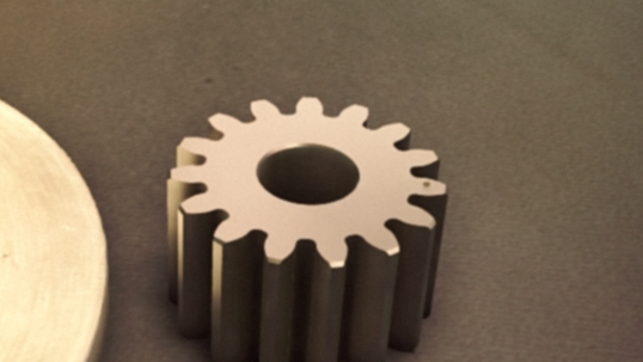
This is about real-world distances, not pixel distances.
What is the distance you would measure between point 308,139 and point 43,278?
47 millimetres

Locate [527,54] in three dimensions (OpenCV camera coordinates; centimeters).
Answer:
(4.4, -2.7, 27.8)

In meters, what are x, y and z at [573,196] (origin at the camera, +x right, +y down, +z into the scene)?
(0.045, 0.003, 0.239)

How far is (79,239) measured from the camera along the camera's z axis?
0.681ft

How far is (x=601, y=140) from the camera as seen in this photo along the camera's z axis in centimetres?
25.3

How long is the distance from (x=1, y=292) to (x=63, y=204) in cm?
2.3

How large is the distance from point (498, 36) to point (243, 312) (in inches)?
4.51

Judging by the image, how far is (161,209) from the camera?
8.97 inches

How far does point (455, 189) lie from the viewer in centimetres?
23.8

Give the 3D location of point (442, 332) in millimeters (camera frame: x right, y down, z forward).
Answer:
(19, 24, 208)

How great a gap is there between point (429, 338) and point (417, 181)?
0.027 meters

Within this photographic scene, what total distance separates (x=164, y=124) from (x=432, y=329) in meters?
0.071

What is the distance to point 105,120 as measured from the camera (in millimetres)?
249

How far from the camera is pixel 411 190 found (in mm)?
195

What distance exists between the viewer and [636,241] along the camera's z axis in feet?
0.752

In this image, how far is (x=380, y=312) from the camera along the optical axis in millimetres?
190

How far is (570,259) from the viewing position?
0.735ft
